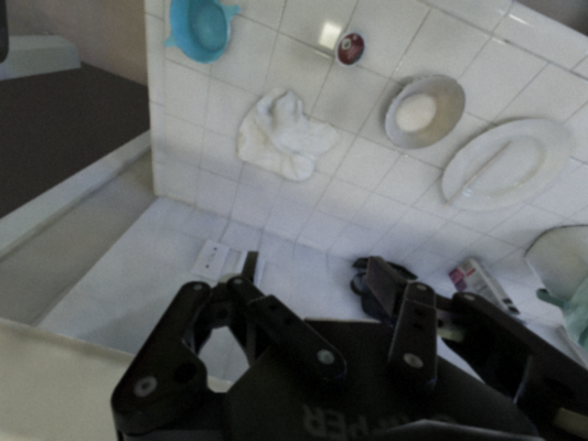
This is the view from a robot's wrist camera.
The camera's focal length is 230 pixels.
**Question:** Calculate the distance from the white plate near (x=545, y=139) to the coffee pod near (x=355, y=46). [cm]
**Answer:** 41.3

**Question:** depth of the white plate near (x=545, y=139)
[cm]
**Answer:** 48.8

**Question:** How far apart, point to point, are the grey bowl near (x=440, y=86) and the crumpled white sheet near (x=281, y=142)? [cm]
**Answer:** 30.2

